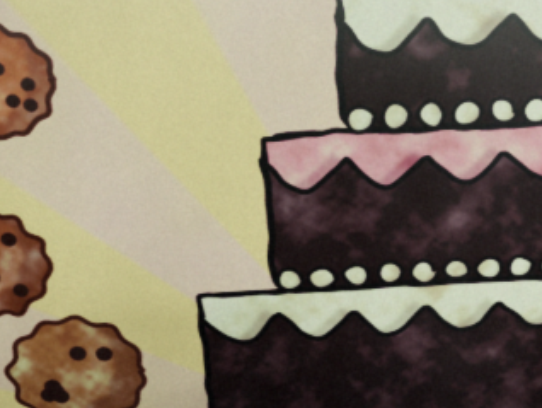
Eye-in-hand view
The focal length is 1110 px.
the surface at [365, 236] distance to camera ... 13.2 cm
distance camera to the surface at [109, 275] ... 13.4 cm
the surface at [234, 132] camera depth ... 12.7 cm
